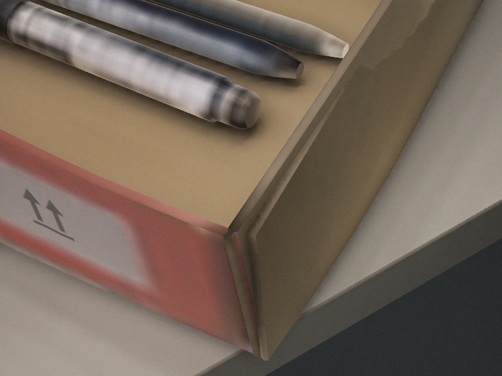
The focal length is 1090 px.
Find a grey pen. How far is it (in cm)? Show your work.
Position in the image: (289, 28)
Edges: (246, 32), (254, 6)
Apparent size = √((254 − 246)² + (32 − 6)²) = 27 px
True size ≈ 1.1 cm
Depth = focal length × true size ÷ apparent size = 1090 × 1.1 ÷ 27 = 44.4 cm
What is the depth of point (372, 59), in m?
0.343
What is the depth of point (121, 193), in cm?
31.2
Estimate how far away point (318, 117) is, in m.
0.321
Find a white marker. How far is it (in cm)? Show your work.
Position in the image: (202, 93)
Edges: (119, 84), (135, 41)
Apparent size = √((135 − 119)² + (84 − 41)²) = 46 px
True size ≈ 1.8 cm
Depth = focal length × true size ÷ apparent size = 1090 × 1.8 ÷ 46 = 42.7 cm
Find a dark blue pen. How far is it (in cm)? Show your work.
Position in the image: (257, 60)
Edges: (169, 44), (180, 12)
Apparent size = √((180 − 169)² + (44 − 12)²) = 34 px
True size ≈ 1.3 cm
Depth = focal length × true size ÷ apparent size = 1090 × 1.3 ÷ 34 = 41.7 cm
